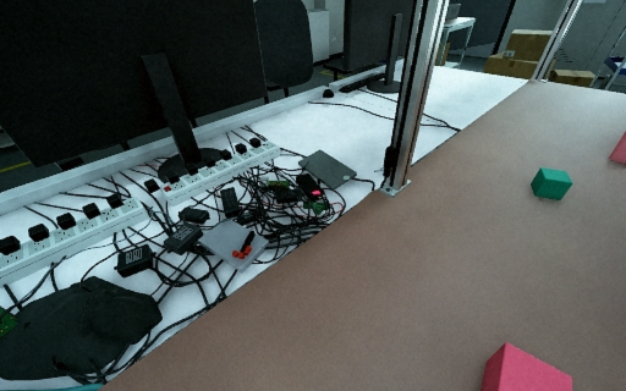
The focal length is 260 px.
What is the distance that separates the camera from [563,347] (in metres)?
0.356

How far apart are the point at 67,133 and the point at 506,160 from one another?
1081 mm

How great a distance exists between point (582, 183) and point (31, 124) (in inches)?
48.23

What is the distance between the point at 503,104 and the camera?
1046 millimetres

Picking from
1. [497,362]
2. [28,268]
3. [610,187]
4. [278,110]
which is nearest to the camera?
[497,362]

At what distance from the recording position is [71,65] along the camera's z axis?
51.4 cm

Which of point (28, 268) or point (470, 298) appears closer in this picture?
point (470, 298)

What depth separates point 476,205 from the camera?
1.920 feet

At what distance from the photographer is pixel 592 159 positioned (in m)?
0.712

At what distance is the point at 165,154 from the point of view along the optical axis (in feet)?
2.738

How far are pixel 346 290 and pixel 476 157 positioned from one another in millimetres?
583

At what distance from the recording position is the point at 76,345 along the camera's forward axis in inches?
14.54

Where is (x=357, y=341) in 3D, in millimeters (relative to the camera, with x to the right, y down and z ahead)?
(64, 210, 373)

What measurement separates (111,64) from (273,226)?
0.491m

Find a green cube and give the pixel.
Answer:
[544, 177]

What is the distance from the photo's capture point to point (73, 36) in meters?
0.499

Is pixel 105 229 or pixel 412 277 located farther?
pixel 105 229

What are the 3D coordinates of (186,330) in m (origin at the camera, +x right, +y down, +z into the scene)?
(-0.193, 0.206, 0.394)
